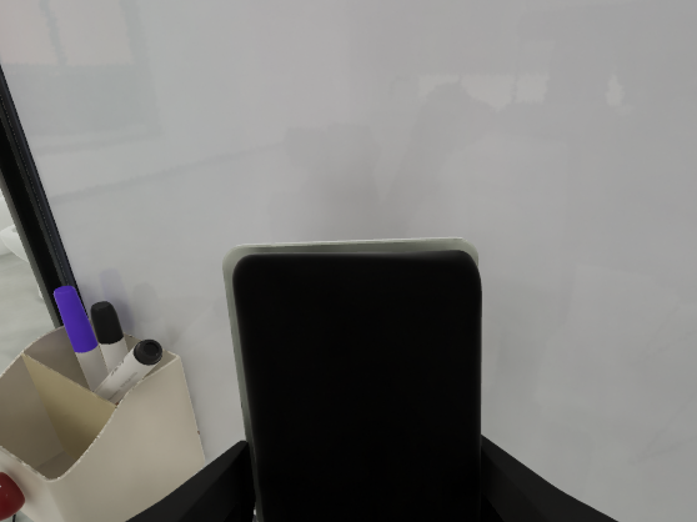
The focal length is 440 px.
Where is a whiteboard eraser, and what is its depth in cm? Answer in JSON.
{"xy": [386, 324], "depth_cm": 8.1}
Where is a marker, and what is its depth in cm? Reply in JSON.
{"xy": [100, 317], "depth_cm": 30.7}
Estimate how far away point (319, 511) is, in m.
0.092
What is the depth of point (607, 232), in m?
0.147
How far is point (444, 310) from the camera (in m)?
0.083
